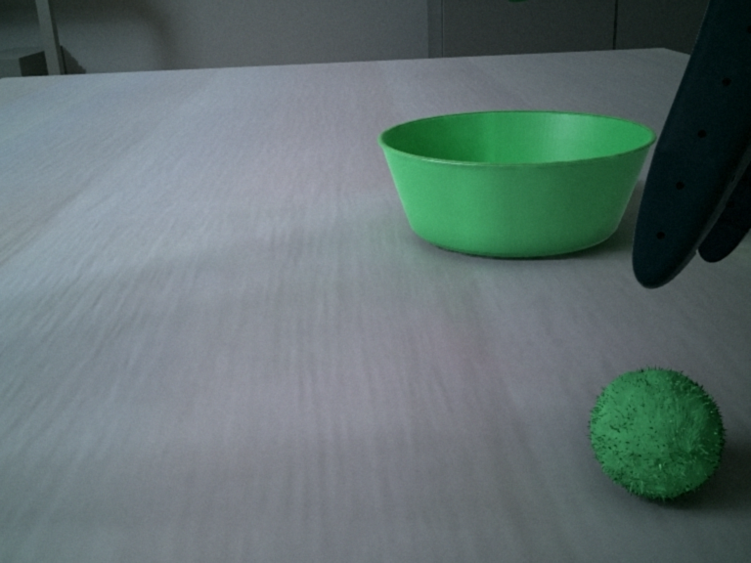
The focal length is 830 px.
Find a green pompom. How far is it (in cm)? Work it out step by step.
Position in the image: (640, 419)
Edge pixels: (631, 371), (681, 495)
Apparent size = √((681 − 631)² + (495 − 371)²) = 134 px
True size ≈ 2.7 cm
Distance = focal length × true size ÷ apparent size = 830 × 2.7 ÷ 134 = 16.7 cm
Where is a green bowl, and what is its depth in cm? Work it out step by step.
Position in the image: (508, 200)
Edge pixels: (395, 183), (635, 183)
Apparent size = 635 − 395 = 240 px
True size ≈ 9.4 cm
Distance = focal length × true size ÷ apparent size = 830 × 9.4 ÷ 240 = 32.5 cm
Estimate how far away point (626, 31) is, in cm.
193.0
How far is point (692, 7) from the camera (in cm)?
191.3
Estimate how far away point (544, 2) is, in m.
1.904
